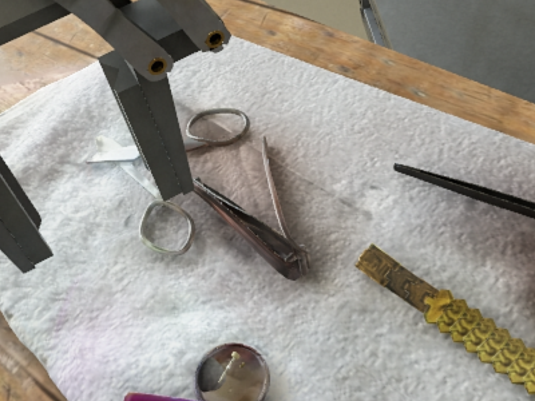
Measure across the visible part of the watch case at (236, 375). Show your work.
Actual size ~ 2.7 cm
Edge pixels: (196, 368), (270, 381)
Apparent size = sqrt((270 - 196)**2 + (381 - 368)**2) = 75 px
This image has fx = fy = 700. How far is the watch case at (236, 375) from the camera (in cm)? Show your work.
Distance = focal length * actual size / apparent size = 700 * 2.7 / 75 = 25.2 cm
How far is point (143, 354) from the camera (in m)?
0.260
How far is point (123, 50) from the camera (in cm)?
20.1
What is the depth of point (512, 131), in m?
0.304
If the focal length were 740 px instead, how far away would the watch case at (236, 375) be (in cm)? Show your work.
Distance = focal length * actual size / apparent size = 740 * 2.7 / 75 = 26.6 cm
